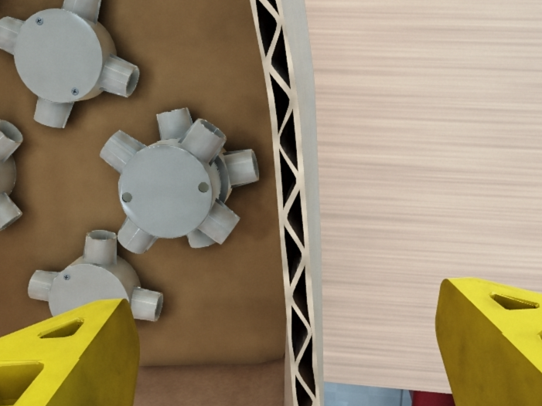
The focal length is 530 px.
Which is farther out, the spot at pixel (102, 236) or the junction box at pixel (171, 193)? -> the spot at pixel (102, 236)
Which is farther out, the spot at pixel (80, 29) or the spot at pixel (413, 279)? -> the spot at pixel (413, 279)
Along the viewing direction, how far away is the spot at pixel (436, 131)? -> 0.379 metres
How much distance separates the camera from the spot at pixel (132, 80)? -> 0.377 metres
